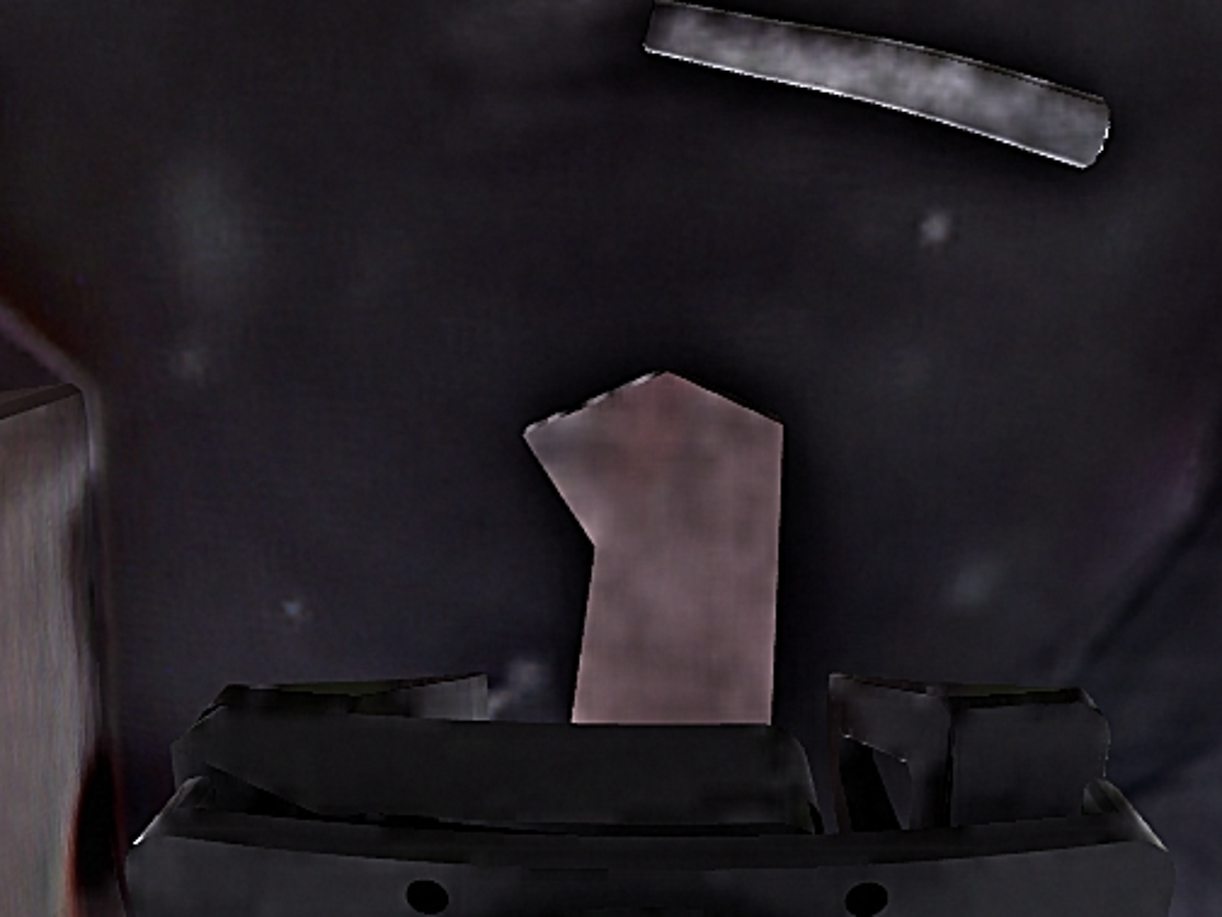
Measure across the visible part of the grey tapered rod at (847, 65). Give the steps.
True size ≈ 7.4 cm
Endpoints: (650, 12), (1107, 135)
Size in the image = √((1107 − 650)² + (135 − 12)²) = 473 px
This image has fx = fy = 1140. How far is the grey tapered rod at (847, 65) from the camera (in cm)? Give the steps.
Distance from the camera = focal length × true size ÷ size in the image = 1140 × 7.4 ÷ 473 = 17.8 cm
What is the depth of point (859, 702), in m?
0.17
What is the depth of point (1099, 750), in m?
0.12
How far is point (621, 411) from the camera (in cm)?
18.6
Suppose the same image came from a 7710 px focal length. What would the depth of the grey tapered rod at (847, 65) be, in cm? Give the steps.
Distance from the camera = focal length × true size ÷ size in the image = 7710 × 7.4 ÷ 473 = 120.6 cm
